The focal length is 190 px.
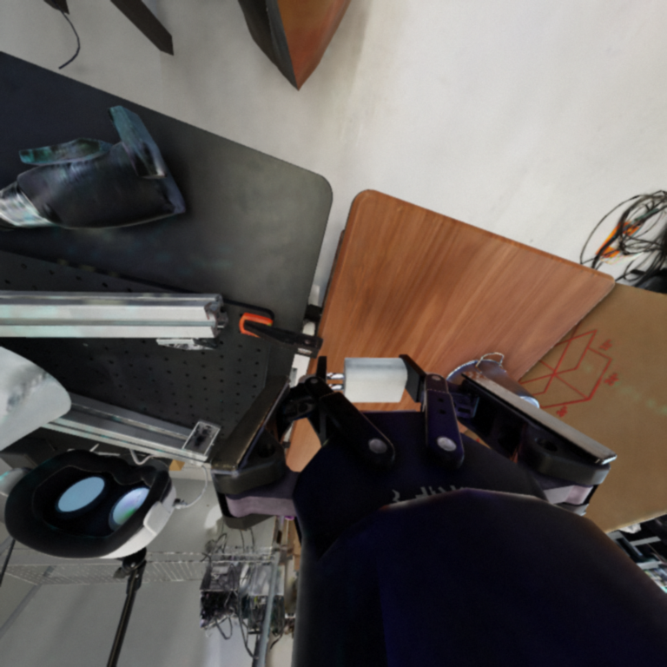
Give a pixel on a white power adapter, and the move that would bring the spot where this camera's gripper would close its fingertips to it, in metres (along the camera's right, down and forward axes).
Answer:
[374,373], offset (0.007, 0.005, -0.024)

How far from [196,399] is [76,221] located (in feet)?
0.870

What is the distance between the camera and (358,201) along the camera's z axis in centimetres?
18.7

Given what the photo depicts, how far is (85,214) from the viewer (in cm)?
17.3

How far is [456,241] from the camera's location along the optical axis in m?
0.209

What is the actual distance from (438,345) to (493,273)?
0.357 ft

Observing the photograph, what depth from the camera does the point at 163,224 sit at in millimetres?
207

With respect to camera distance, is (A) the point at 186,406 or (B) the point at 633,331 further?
(A) the point at 186,406

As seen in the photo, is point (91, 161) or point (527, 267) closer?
point (91, 161)

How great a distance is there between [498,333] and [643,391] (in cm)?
13.9

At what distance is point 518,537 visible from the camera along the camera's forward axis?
0.031m

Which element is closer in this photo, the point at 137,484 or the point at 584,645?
the point at 584,645

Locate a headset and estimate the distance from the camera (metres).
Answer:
[90,491], 0.312 metres

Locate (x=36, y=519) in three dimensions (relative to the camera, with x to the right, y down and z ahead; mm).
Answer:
(-401, 252, 262)

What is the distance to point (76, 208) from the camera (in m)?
0.171

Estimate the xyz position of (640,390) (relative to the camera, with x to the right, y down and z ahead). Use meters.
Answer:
(0.341, 0.063, 0.216)

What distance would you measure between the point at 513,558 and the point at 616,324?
392 millimetres

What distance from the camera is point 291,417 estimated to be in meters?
0.114

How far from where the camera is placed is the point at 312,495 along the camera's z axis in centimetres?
6.0
